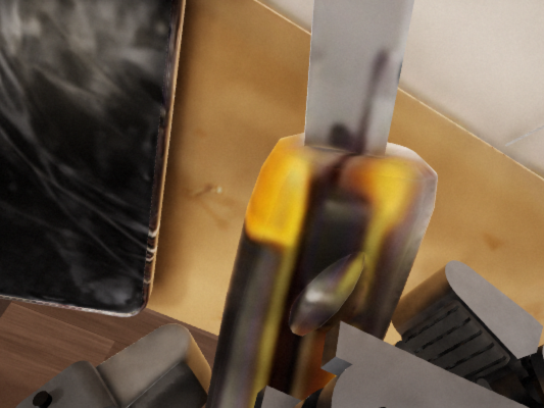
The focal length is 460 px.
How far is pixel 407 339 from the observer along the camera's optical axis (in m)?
0.121

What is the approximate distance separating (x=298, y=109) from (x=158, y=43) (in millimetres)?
54

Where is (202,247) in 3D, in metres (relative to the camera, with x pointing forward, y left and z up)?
(0.202, 0.031, -0.019)

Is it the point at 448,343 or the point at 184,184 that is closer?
the point at 448,343

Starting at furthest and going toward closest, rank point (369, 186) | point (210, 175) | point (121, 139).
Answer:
point (210, 175)
point (121, 139)
point (369, 186)

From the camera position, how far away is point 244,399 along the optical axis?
0.118m

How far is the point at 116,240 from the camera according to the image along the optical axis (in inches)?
7.31

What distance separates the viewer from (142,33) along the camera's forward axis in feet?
0.471

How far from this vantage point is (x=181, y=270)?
20.9 centimetres

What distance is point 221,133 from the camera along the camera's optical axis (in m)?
0.174

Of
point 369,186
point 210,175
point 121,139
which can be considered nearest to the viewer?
point 369,186

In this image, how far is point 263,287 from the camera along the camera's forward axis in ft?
0.341

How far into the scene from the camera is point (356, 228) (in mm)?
100

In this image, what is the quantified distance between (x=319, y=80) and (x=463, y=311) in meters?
0.064

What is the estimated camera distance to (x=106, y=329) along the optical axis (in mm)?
1620

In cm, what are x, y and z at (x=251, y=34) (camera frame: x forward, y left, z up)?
(15.5, 0.7, 5.8)

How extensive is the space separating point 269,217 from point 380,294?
1.40 inches

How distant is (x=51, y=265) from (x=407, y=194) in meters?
0.157

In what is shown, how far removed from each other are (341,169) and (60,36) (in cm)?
10.6

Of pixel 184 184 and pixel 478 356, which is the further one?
pixel 184 184

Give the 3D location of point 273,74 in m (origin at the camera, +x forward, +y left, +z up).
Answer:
(0.162, 0.000, 0.046)

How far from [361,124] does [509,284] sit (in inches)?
6.28
